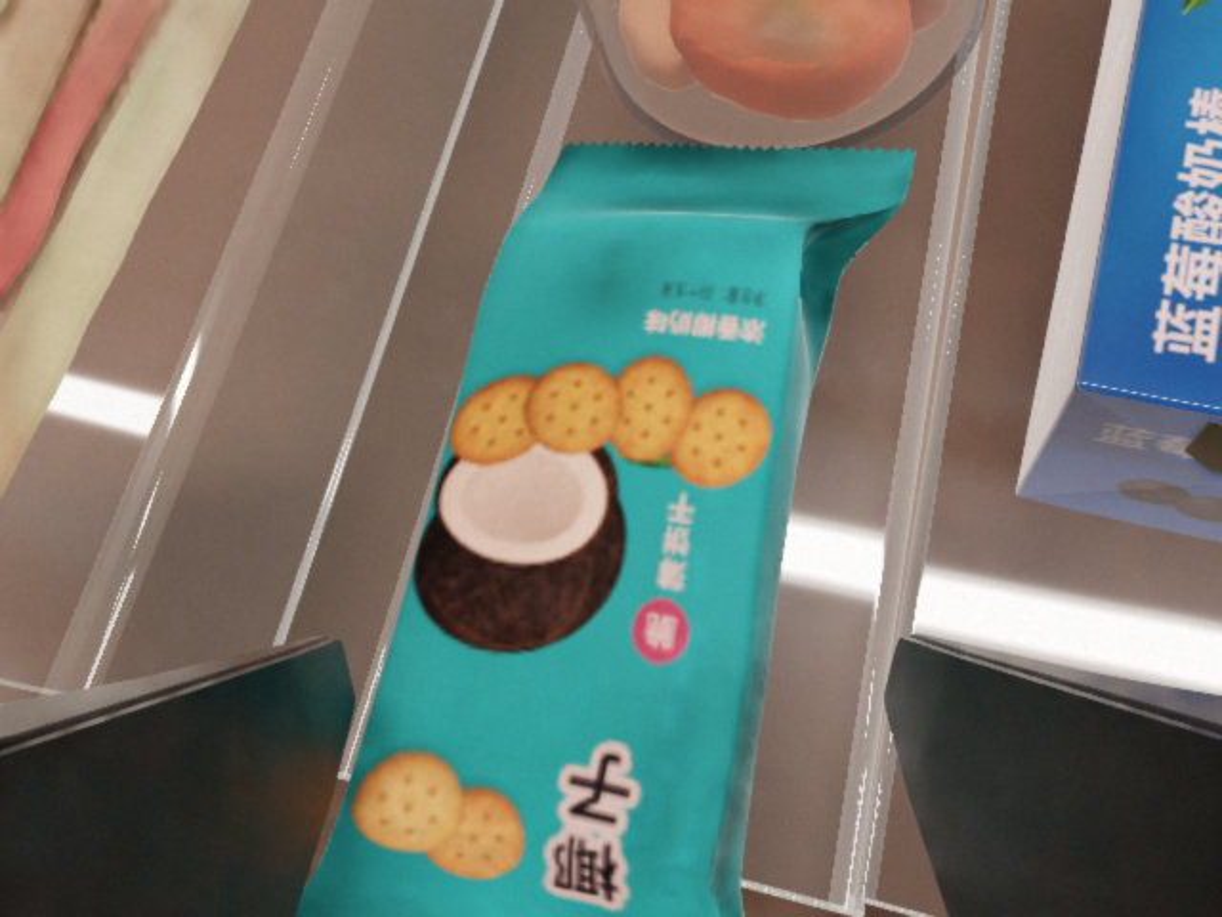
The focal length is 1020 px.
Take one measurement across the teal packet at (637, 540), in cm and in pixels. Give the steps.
Actual size: about 4.8 cm
Opposite edges: (431, 494), (780, 573)
Size in pixels = sqrt((780 - 431)^2 + (573 - 494)^2) = 358 px
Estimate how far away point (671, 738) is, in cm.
11.7
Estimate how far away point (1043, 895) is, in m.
0.082
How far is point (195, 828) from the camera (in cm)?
8.0
